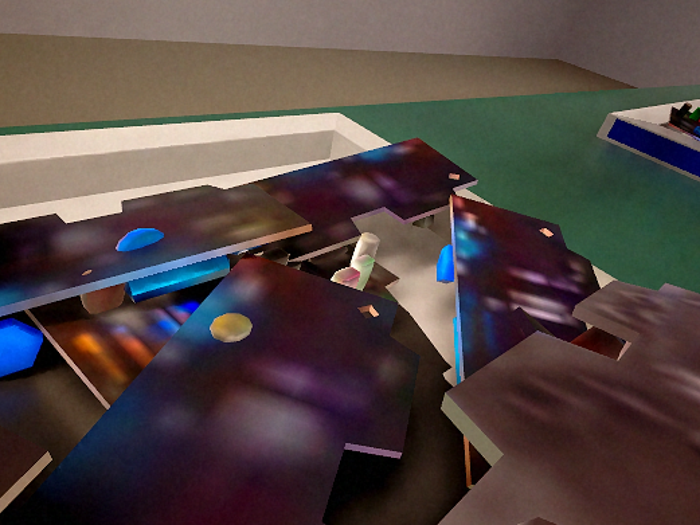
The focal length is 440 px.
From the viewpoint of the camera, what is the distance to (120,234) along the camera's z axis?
3.63 inches

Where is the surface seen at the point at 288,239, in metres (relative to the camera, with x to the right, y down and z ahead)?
(-0.016, -0.006, 0.115)

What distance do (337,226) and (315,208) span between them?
1.1 centimetres

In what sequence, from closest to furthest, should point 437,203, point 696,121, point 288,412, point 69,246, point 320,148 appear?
1. point 288,412
2. point 69,246
3. point 437,203
4. point 320,148
5. point 696,121

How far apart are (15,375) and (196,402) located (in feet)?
0.12

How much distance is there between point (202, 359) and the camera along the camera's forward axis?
6.9 cm

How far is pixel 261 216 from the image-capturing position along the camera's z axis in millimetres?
99

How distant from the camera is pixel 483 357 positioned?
8.4 centimetres

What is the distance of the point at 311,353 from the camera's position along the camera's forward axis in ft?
0.24

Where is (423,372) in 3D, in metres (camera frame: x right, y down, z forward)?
(0.019, 0.028, 0.109)

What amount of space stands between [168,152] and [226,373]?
0.361 ft

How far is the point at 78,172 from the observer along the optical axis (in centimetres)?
13.8

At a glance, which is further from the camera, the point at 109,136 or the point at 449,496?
the point at 109,136

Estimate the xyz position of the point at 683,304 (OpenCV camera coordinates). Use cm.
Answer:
(5.2, 0.6, 6.6)

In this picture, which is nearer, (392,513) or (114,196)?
(392,513)

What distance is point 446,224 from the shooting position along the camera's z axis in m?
0.16

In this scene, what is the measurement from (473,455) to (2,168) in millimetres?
141

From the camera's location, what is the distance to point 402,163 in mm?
144

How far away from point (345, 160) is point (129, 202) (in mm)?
67

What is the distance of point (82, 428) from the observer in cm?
7.1

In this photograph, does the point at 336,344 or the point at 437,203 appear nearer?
the point at 336,344

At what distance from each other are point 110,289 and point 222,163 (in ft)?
0.32

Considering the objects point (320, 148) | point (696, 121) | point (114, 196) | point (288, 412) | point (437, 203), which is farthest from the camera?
point (696, 121)
